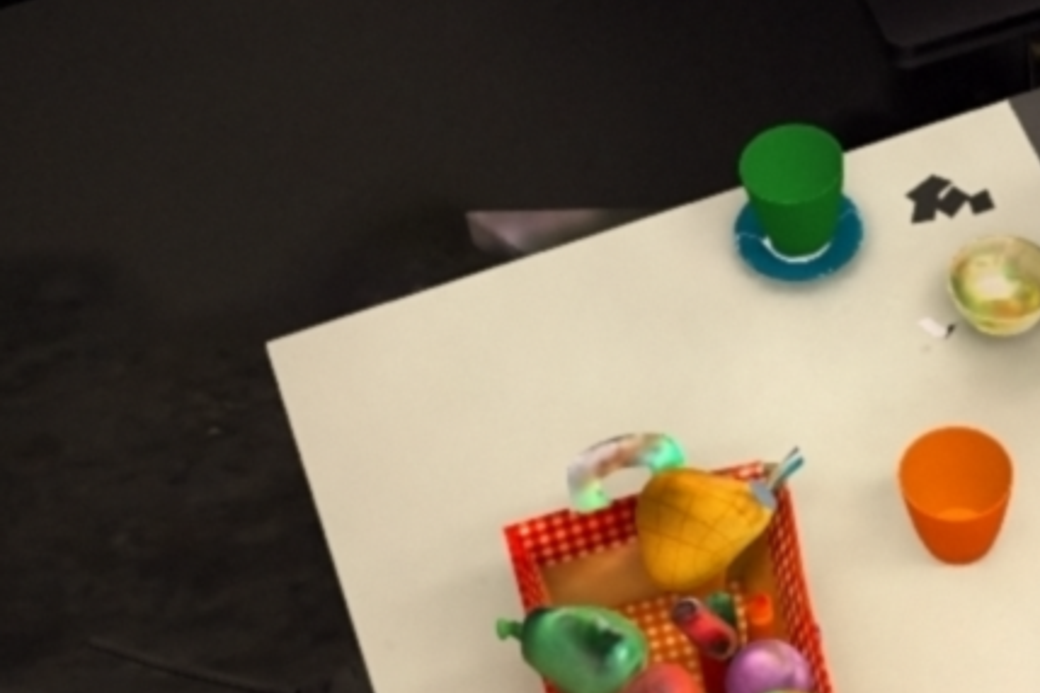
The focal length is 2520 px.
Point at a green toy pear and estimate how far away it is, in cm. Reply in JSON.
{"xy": [568, 660], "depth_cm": 158.5}
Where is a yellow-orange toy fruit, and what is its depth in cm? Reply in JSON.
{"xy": [701, 502], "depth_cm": 161.6}
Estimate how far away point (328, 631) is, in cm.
267.3
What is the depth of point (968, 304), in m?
1.873
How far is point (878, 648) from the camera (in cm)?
171.9
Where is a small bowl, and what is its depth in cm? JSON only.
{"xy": [983, 291], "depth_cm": 188.2}
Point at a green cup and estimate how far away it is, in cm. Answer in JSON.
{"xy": [784, 170], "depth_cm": 191.1}
